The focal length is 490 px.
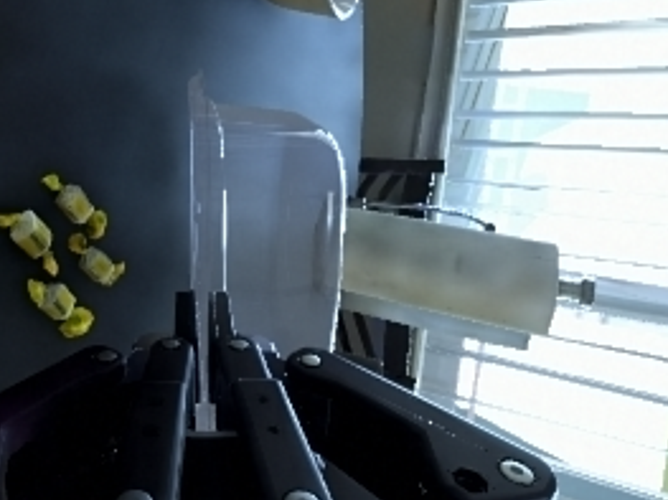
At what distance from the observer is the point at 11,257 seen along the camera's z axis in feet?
0.697

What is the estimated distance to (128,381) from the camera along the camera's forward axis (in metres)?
0.119

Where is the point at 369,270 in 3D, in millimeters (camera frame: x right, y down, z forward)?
(29, 21, 746)

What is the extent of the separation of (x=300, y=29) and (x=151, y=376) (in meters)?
0.530

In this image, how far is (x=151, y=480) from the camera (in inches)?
3.21

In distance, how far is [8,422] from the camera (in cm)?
9.1

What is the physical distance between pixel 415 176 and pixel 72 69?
2.869 ft

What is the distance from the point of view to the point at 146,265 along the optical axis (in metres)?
0.333

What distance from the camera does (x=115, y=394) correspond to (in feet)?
0.382

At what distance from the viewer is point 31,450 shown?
0.101 m

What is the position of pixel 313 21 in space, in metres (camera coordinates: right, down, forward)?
(-0.034, -0.285, 0.596)

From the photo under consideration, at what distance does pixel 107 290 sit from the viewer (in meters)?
0.295

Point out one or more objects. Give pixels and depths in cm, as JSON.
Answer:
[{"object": "paper towel roll", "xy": [486, 280], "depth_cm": 71.4}]
